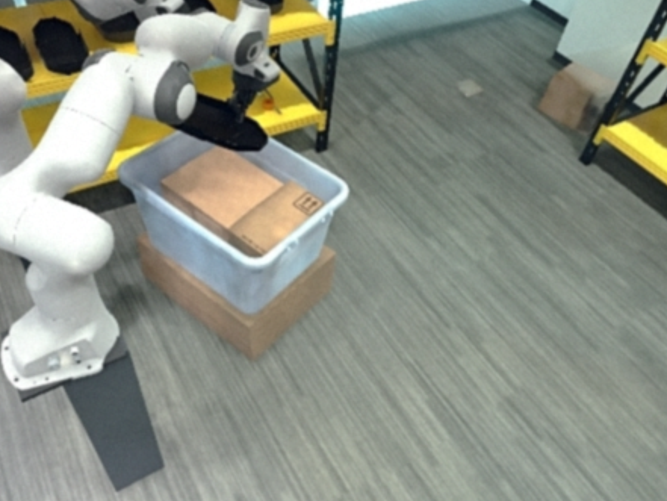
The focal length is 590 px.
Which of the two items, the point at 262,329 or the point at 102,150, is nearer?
the point at 102,150

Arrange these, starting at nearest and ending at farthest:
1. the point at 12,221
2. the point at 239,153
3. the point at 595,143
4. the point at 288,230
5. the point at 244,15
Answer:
the point at 12,221 < the point at 244,15 < the point at 288,230 < the point at 239,153 < the point at 595,143

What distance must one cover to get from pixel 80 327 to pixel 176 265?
2.626 ft

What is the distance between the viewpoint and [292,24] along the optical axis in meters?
2.149

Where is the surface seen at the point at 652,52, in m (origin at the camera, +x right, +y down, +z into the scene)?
(1.250, -0.778, 2.323)

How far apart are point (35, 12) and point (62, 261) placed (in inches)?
60.41

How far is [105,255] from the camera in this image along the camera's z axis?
0.954 metres

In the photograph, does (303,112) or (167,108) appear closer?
(167,108)

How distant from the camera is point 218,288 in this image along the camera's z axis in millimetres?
1820

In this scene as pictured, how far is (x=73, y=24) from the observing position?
2.013 m

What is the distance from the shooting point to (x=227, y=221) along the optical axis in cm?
175.8

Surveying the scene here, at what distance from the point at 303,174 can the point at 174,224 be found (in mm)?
426

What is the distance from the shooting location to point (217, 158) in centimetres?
193.4

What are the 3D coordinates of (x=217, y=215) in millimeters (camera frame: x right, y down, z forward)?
(-351, -105, 1771)

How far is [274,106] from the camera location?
2.467 m

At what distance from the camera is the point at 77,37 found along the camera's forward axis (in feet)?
6.277

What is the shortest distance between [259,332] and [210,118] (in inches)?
26.36

